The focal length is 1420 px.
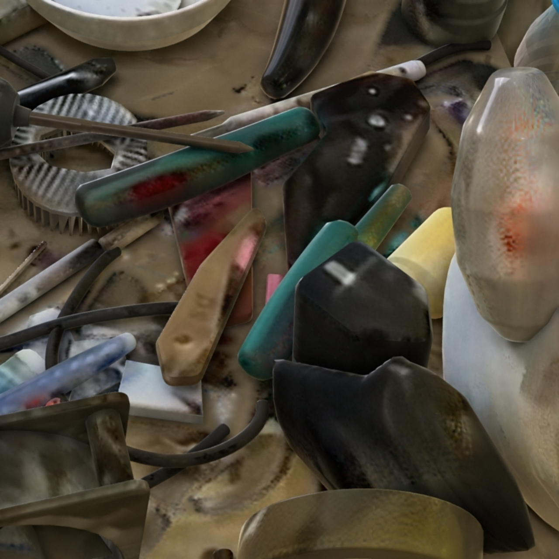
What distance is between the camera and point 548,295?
542mm

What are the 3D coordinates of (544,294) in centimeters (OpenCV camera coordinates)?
(10.1, 0.6, 54.1)

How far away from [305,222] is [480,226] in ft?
0.481

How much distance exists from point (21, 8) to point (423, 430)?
0.333 metres

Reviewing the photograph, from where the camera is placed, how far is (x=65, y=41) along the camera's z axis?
752mm

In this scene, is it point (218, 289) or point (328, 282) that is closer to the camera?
point (328, 282)

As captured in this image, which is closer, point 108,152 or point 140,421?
point 140,421

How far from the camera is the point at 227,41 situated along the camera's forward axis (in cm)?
76.3

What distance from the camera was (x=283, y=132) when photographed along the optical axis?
69.0 cm

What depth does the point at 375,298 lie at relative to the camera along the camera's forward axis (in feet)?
1.867

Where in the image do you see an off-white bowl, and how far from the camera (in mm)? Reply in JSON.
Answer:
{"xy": [142, 32], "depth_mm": 711}

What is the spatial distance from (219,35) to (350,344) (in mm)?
261

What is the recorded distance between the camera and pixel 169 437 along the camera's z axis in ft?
2.031

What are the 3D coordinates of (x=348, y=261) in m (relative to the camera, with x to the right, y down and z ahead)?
(0.028, -0.007, 0.579)

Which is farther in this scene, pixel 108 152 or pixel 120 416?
pixel 108 152

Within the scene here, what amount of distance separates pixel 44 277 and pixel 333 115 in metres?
0.167

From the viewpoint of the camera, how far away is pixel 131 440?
0.616 meters

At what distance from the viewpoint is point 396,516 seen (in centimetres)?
50.8

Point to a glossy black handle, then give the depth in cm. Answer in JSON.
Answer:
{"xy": [316, 17], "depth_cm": 73.9}
